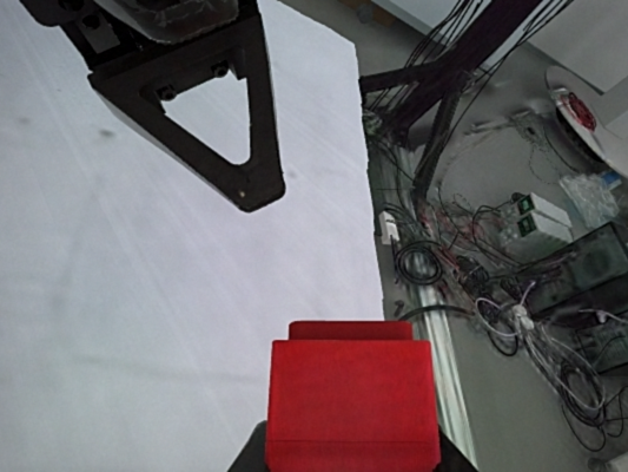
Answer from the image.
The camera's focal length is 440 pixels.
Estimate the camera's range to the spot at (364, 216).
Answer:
43.0cm, roughly.
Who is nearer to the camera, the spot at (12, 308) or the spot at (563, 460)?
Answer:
The spot at (12, 308) is closer.
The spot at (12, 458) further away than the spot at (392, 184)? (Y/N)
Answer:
N.
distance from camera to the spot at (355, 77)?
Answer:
Around 55.0cm.
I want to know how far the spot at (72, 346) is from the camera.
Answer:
The camera is 25.5cm from the spot at (72, 346).
